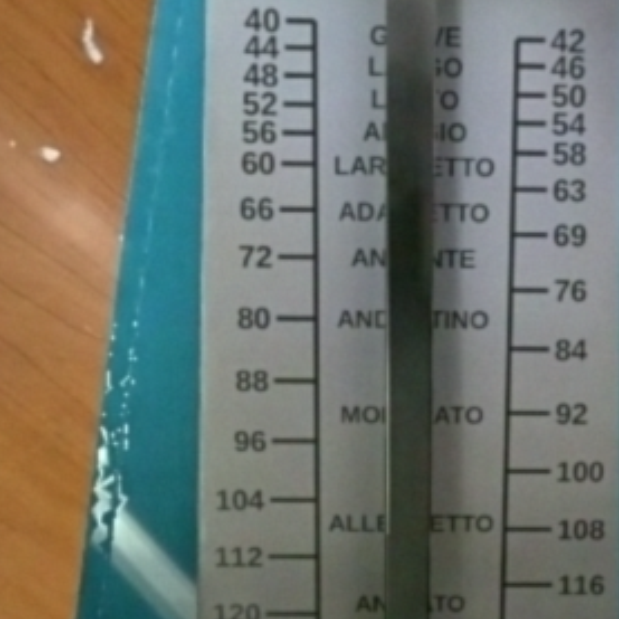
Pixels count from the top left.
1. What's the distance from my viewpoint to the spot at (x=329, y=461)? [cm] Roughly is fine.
Approximately 5 centimeters
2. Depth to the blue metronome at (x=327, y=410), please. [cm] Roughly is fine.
Approximately 5 centimeters
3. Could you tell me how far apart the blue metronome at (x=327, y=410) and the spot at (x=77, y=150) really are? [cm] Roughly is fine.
Approximately 15 centimeters
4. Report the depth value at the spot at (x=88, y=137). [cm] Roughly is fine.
Approximately 17 centimeters
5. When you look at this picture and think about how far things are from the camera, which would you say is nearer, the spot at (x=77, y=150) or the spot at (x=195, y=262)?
The spot at (x=195, y=262)
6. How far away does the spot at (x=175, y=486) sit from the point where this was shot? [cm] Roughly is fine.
Approximately 5 centimeters
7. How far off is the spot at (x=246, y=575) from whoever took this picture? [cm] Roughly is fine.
Approximately 5 centimeters
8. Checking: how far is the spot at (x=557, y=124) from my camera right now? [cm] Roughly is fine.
Approximately 4 centimeters
